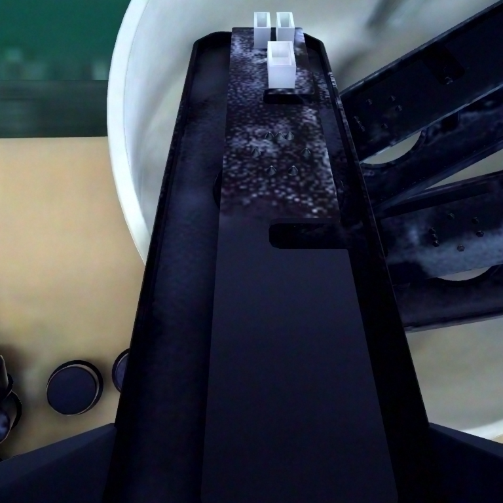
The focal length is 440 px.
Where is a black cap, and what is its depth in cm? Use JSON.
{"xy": [73, 382], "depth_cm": 16.1}
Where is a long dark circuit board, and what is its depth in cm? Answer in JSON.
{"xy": [300, 326], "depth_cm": 7.3}
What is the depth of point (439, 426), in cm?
6.9
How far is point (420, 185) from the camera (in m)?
0.147
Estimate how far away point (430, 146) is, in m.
0.153
